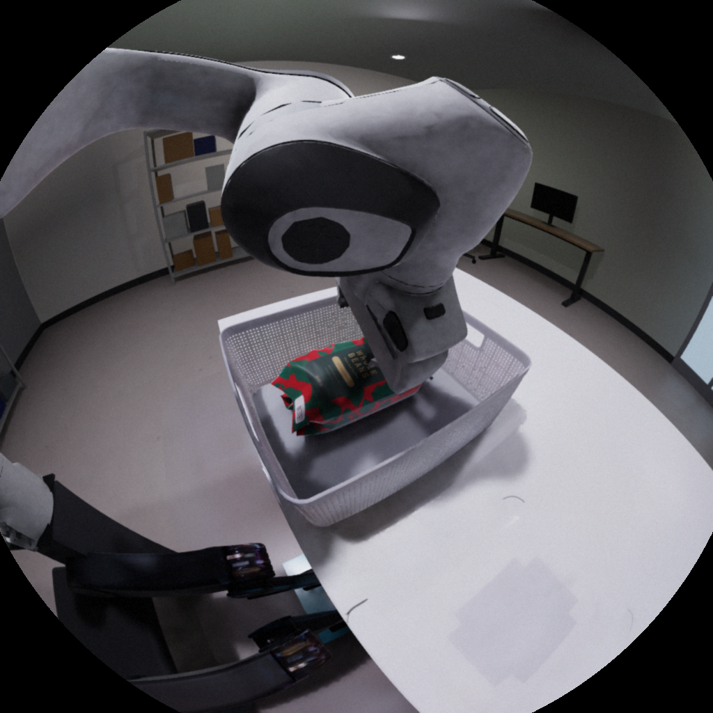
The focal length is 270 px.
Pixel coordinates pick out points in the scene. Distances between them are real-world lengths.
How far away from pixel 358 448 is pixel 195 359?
65.98 inches

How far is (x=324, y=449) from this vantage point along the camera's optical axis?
35.2cm

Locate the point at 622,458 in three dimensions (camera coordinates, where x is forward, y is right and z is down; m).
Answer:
(0.301, 0.480, 0.184)

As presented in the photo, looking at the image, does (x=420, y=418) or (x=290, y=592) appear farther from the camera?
(x=290, y=592)

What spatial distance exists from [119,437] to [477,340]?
177.4 centimetres

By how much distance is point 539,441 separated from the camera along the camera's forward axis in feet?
1.161

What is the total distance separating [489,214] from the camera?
0.425 ft

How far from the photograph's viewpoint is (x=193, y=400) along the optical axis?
136.1 centimetres

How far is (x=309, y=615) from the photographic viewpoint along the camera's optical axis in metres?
0.403

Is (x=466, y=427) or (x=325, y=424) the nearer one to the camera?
(x=466, y=427)

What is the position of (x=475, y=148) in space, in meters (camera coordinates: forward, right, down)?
(0.093, 0.055, -0.096)

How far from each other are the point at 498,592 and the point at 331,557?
19.9cm

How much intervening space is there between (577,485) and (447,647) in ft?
0.960

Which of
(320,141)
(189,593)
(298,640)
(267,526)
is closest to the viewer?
(320,141)

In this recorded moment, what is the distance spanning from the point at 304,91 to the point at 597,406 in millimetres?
650

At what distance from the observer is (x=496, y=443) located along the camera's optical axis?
0.358 meters

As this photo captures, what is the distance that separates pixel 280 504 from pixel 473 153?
0.369 m

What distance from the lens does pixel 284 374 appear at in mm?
359

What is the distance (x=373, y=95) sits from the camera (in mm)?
90

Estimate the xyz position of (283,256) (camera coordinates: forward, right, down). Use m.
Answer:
(0.127, -0.037, -0.050)

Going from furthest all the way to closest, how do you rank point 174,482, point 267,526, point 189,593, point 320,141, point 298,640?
point 174,482, point 267,526, point 189,593, point 298,640, point 320,141

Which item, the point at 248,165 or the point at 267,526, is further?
the point at 267,526

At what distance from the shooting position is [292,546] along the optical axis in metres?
0.833
